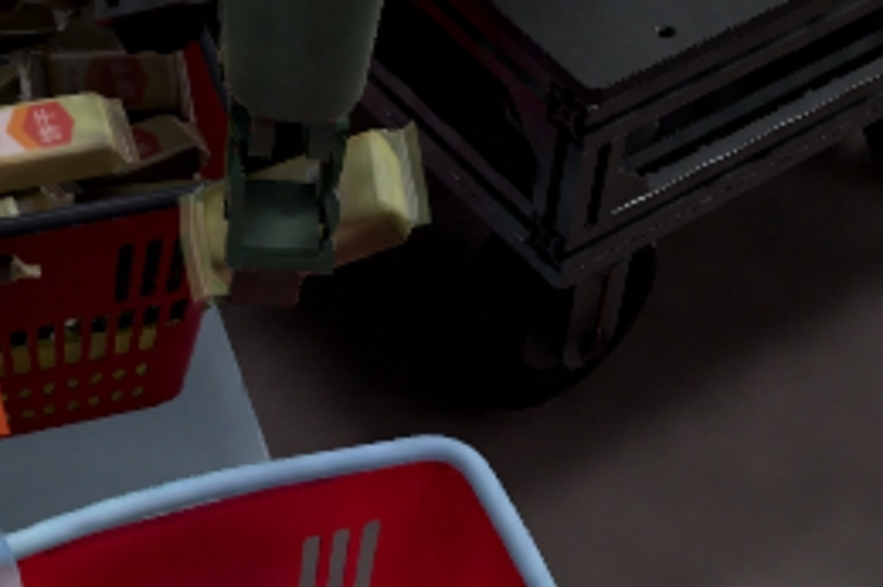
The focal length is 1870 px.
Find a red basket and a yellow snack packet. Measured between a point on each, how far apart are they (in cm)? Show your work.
Red basket: at (76, 256), depth: about 88.9 cm
Yellow snack packet: at (59, 134), depth: about 89.8 cm
Offset in the image plane: about 6.1 cm
Depth offset = 89.8 - 88.9 = 0.9 cm
Straight-line distance = sqrt(offset in the image plane^2 + depth offset^2) = sqrt(6.1^2 + 0.9^2) = 6.2 cm
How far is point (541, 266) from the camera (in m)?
0.98
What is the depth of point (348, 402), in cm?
121.8
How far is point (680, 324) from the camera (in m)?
1.31
